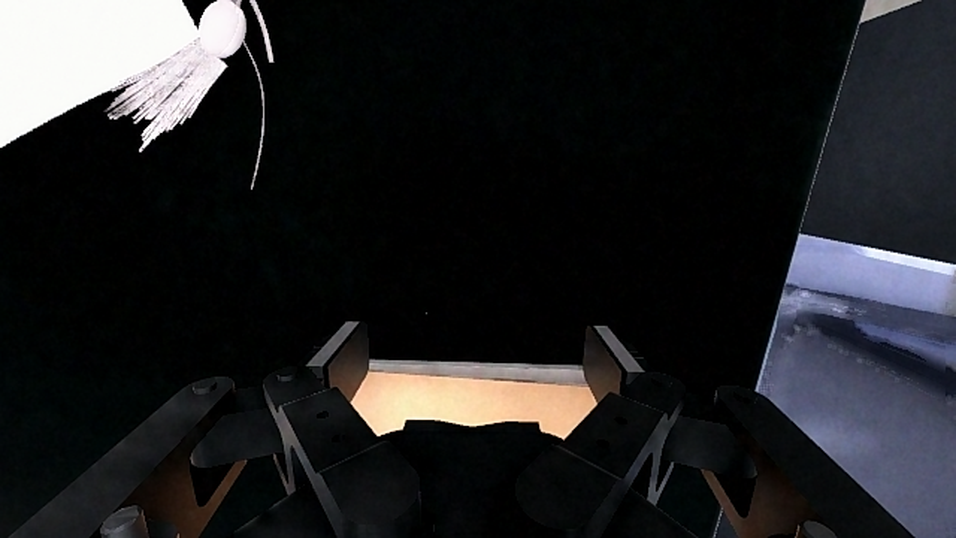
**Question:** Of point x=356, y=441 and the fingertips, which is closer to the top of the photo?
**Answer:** the fingertips

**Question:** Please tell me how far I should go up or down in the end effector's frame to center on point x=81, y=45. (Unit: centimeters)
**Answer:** up 11.1

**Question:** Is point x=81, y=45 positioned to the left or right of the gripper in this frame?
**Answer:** left

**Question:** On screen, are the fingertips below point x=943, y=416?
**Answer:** no

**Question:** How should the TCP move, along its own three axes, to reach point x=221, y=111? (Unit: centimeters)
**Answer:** left 9.7, up 8.9, forward 1.1

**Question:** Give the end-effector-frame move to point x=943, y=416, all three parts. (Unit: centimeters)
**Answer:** right 27.6, down 7.3, forward 5.4

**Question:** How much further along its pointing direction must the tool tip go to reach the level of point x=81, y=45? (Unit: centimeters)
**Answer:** 0.7

